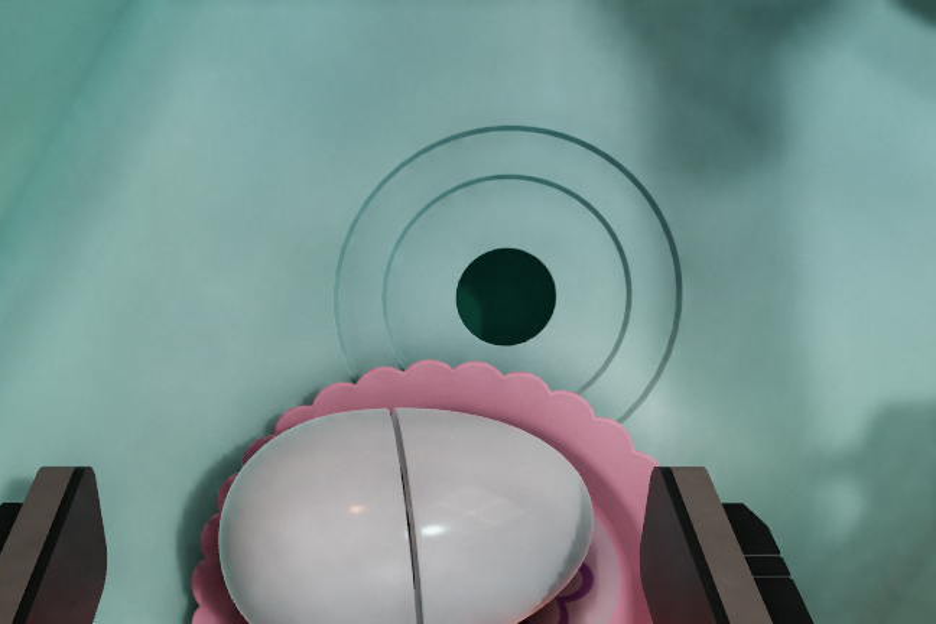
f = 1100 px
hand lined up w/ the surface at 737,195 to within 4 centimetres? no
hand lined up w/ the surface at 903,243 to within 4.4 centimetres? no
How far should the end effector advance along its axis to be level with the surface at 903,243? For the fingertips to be even with the surface at 903,243, the arm must advance 3.9 centimetres.
Still short of the surface at 737,195 after the jaws advance 10 centimetres straight ahead? no
